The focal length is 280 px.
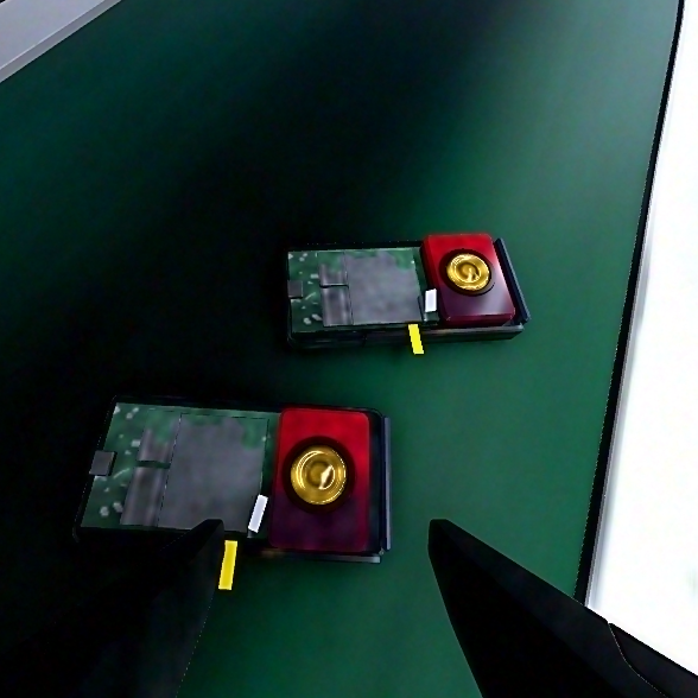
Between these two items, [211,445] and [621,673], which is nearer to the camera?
[621,673]

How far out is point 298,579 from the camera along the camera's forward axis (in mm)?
93

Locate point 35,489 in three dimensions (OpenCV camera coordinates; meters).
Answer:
(-0.124, 0.056, 0.091)

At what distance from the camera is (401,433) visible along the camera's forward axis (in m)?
0.123

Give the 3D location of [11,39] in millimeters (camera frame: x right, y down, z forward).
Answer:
(-236, -208, 198)

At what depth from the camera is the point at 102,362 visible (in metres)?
0.116

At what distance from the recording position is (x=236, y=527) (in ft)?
0.287

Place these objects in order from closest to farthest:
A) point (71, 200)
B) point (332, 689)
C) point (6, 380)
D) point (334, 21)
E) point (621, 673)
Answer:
1. point (621, 673)
2. point (332, 689)
3. point (6, 380)
4. point (71, 200)
5. point (334, 21)

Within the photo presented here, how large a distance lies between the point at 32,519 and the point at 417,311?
177 millimetres

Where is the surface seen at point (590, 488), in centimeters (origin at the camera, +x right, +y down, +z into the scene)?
(9.9, 6.2, 12.5)

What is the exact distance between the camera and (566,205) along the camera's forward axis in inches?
7.92

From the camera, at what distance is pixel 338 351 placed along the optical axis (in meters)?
0.136

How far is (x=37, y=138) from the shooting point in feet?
0.555

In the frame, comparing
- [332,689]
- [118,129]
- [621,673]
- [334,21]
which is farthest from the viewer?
[334,21]

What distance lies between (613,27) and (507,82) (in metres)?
0.138

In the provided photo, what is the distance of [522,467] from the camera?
12.5 centimetres

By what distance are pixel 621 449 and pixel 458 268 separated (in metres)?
0.104

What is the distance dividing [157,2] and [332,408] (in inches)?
14.02

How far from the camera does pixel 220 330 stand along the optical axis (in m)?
0.132

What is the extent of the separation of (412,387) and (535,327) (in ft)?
0.244

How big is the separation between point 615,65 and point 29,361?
0.443 meters

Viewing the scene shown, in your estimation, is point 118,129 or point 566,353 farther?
point 118,129
